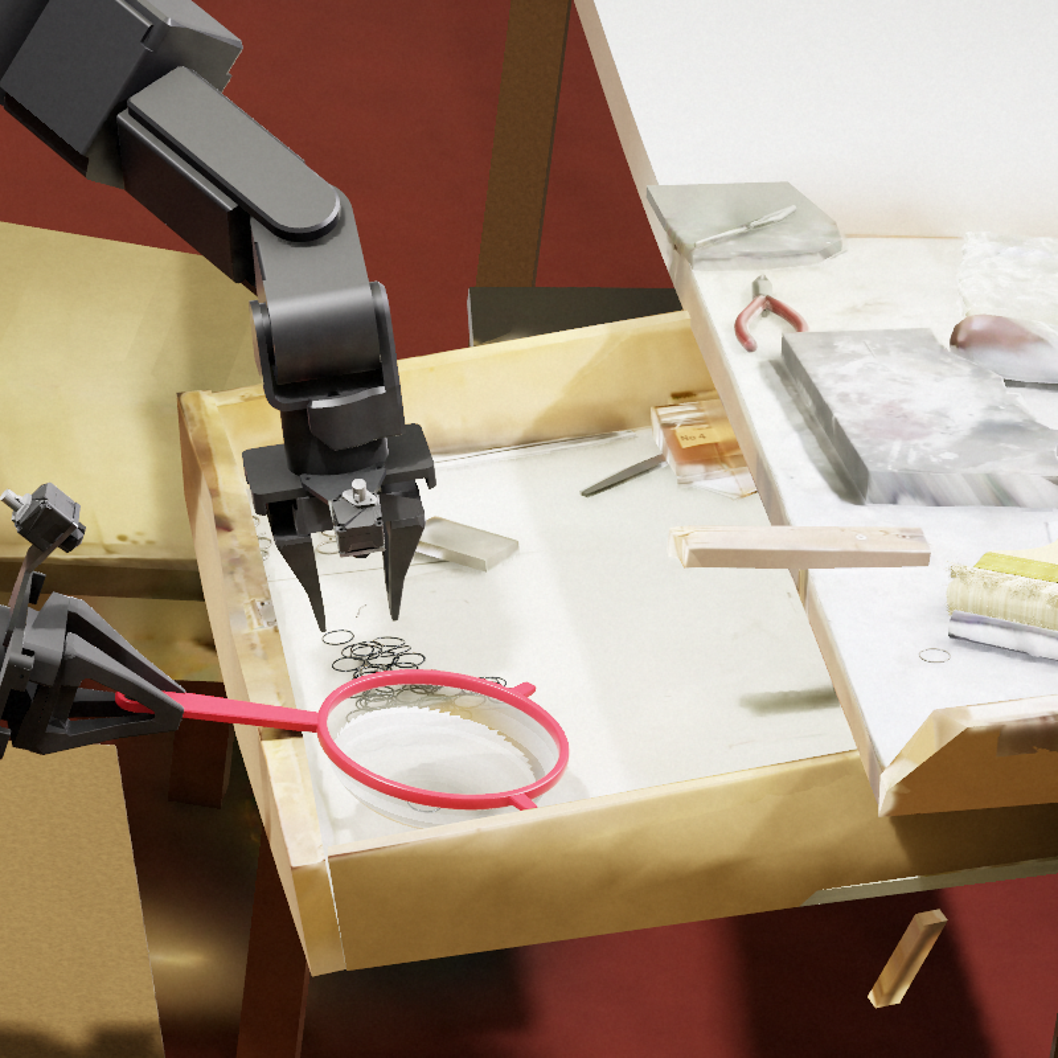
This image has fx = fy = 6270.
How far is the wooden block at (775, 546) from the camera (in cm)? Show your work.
True span: about 14.2 cm
Edges: (666, 546), (929, 548)
Apparent span = sqrt((929 - 666)^2 + (548 - 546)^2) = 263 px
Distance = focal length * true span / apparent span = 6270 * 14.2 / 263 = 338.5 cm
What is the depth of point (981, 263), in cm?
376.8
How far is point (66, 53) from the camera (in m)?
3.551
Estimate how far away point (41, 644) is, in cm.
331.1
